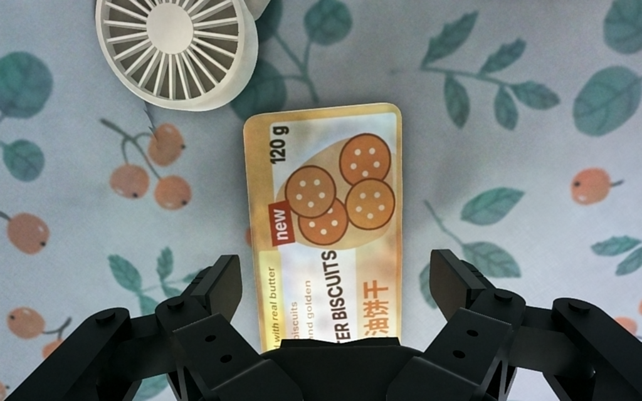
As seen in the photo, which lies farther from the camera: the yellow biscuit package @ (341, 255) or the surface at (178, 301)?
The yellow biscuit package @ (341, 255).
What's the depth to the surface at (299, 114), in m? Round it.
Approximately 0.15 m.
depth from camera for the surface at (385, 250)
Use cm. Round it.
Approximately 16 cm.
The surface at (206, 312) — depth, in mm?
Approximately 96 mm.
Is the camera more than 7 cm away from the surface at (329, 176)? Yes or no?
Yes.
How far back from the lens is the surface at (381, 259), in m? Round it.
Approximately 0.16 m.
